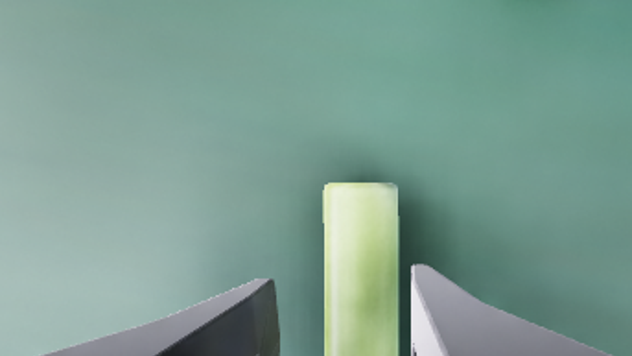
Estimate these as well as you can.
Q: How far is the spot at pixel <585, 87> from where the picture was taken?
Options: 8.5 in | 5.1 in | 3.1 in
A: 5.1 in
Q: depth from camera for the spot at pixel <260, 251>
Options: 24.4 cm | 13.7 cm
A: 13.7 cm
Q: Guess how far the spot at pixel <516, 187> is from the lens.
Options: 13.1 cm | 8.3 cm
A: 13.1 cm
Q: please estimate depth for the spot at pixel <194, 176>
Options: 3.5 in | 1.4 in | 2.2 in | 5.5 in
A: 5.5 in
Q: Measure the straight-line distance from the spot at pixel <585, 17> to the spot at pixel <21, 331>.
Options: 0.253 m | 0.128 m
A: 0.128 m
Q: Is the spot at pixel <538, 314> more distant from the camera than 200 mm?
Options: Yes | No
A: No
